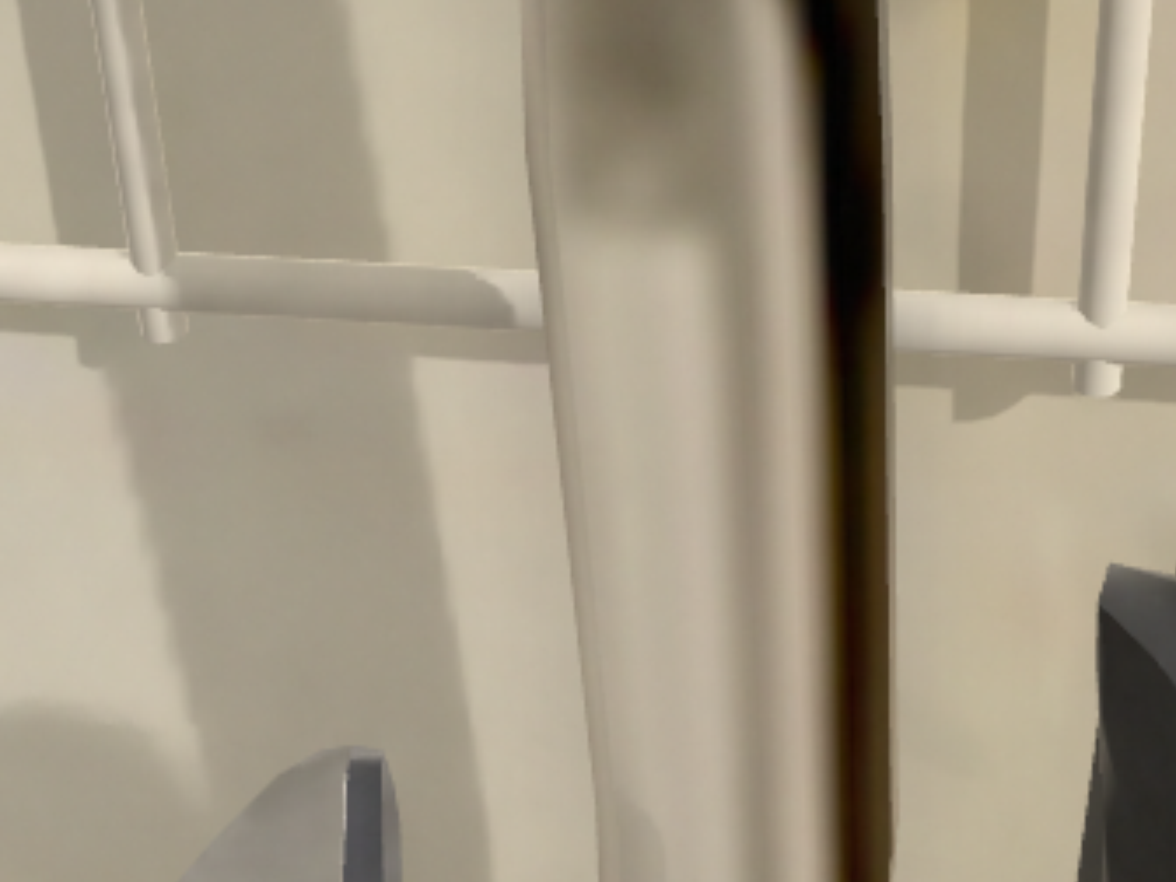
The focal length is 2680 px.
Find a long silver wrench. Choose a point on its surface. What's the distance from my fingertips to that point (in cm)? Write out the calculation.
Where the fingertips would meet: at (716, 814), depth: about 12.9 cm
Long silver wrench: at (761, 302), depth: about 13.3 cm
Forward = object depth - fingertip depth = 13.3 - 12.9 = 0.4 cm
Right of the fingertips: about 0.2 cm
Down from the fingertips: about -2.5 cm
Distance = sqrt(forward^2 + right^2 + down^2) = sqrt(0.4^2 + 0.2^2 + (-2.5)^2) = 2.5 cm
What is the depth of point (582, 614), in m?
0.15
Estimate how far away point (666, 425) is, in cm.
13.8
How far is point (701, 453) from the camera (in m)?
0.14
